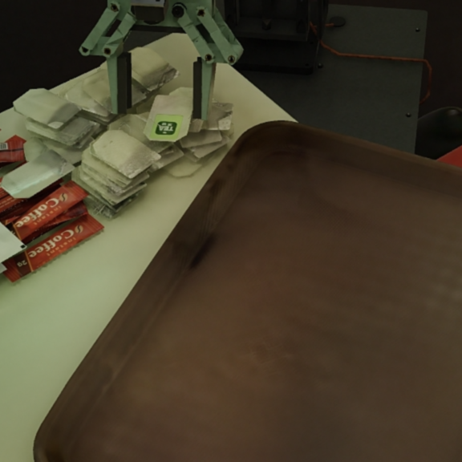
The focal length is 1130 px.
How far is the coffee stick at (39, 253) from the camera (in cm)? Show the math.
Real size ≈ 9.3 cm
Edges: (4, 275), (96, 220)
Apparent size = √((96 − 4)² + (275 − 220)²) = 107 px
Depth = focal length × real size ÷ apparent size = 1130 × 9.3 ÷ 107 = 98.2 cm
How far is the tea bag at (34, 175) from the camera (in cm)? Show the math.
Real size ≈ 6.0 cm
Edges: (7, 191), (64, 159)
Apparent size = √((64 − 7)² + (191 − 159)²) = 65 px
Depth = focal length × real size ÷ apparent size = 1130 × 6.0 ÷ 65 = 104.3 cm
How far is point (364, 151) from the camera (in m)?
1.011
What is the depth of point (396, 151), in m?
1.005
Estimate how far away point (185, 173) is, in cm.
102.1
